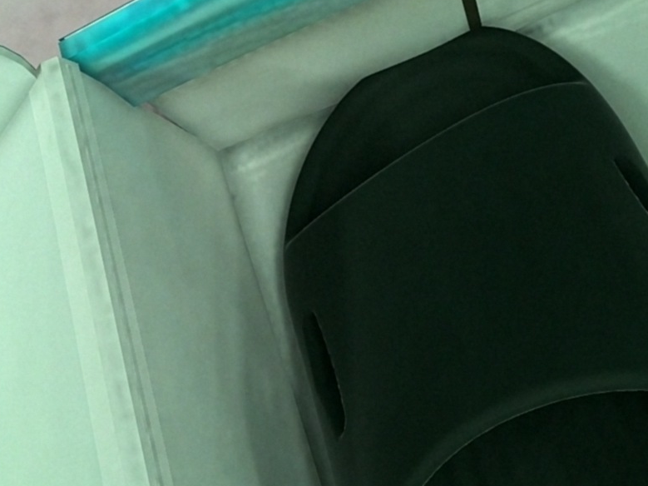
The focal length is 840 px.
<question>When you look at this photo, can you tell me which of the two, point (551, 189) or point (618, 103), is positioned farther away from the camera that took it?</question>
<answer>point (618, 103)</answer>
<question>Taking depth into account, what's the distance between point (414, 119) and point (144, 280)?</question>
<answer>about 114 millimeters</answer>
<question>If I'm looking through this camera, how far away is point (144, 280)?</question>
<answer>about 186 millimeters</answer>
